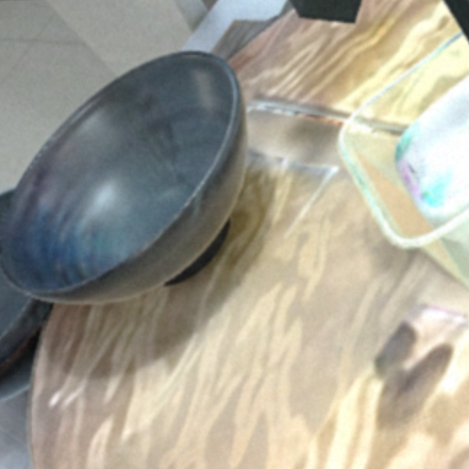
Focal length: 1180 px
Q1. The black bowl @ <69, 227> — how wide is it in reality?
A1. 0.163 metres

Q2. Find the distance between the black bowl @ <69, 227> and the camera.
A2. 0.750 metres

